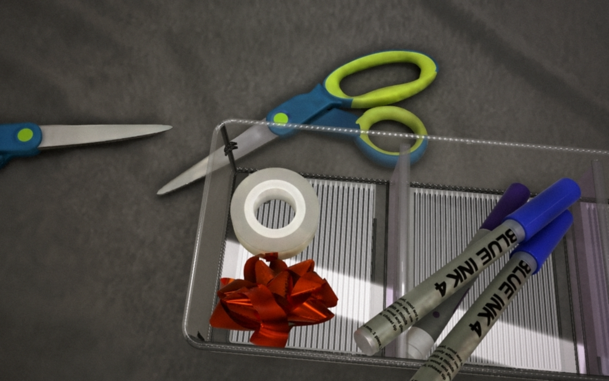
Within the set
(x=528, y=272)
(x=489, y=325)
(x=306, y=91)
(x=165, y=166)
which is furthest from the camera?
(x=306, y=91)

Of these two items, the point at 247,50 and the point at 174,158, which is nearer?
the point at 174,158

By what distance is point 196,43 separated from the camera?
42.1 cm

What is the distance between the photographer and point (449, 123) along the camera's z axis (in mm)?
404

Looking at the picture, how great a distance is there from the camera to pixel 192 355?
1.114 feet

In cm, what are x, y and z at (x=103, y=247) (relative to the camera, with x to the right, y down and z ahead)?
(-12.5, 3.6, 36.7)

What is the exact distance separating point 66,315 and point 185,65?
0.598ft

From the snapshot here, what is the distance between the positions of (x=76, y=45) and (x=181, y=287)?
19.2 cm

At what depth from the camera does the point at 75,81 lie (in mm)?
415

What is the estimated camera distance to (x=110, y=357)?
33.8 centimetres

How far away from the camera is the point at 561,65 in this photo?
1.399 ft

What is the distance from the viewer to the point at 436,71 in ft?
1.330

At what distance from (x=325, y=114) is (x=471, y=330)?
0.173m

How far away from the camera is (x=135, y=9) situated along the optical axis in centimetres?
43.3

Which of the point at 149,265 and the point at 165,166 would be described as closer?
the point at 149,265

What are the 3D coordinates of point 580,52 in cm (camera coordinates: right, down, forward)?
(20.2, -10.1, 43.2)

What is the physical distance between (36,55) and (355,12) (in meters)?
0.231
